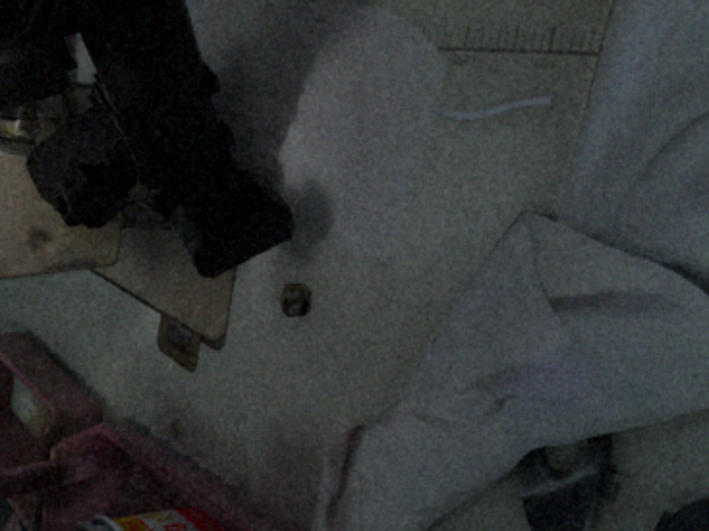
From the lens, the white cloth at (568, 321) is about 275 millimetres away.
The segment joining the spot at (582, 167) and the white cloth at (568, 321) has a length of 69 millimetres.
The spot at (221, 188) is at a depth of 375 millimetres.
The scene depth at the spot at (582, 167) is 287 millimetres.
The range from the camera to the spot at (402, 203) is 364 millimetres.
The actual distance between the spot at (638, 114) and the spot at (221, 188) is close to 223 millimetres.
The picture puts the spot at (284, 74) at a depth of 435 millimetres.
